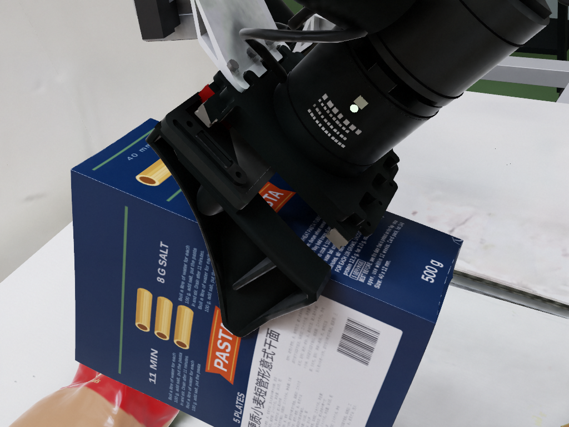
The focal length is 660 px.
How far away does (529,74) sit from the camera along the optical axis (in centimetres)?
102.8

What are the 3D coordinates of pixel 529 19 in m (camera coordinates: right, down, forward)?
(0.087, -0.069, 0.236)

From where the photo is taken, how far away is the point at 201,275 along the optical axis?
341mm

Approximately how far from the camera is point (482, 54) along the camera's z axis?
247mm

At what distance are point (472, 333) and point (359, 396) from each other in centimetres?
36.2

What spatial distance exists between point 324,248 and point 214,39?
111mm

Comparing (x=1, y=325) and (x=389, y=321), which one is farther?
(x=1, y=325)

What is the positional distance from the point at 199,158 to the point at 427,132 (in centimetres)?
71.3

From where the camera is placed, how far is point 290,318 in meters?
0.331

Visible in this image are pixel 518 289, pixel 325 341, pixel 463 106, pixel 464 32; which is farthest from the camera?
pixel 463 106

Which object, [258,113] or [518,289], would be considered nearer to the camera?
[258,113]

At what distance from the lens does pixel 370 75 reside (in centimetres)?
26.1

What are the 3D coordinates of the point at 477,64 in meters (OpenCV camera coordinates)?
(0.073, -0.056, 0.252)

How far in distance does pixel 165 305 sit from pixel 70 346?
48.3 cm

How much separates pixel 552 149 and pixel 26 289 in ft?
2.339

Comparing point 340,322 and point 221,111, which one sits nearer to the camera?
point 221,111

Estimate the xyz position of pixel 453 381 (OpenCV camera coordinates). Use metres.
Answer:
(0.160, 0.159, 0.628)

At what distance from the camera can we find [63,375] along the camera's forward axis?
75.8 cm

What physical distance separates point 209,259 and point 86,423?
355mm

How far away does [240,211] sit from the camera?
284 mm

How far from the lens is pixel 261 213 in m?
0.293

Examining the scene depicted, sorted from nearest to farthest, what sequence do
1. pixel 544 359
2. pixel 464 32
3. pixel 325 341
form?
pixel 464 32, pixel 325 341, pixel 544 359

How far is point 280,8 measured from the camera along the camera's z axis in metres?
0.527
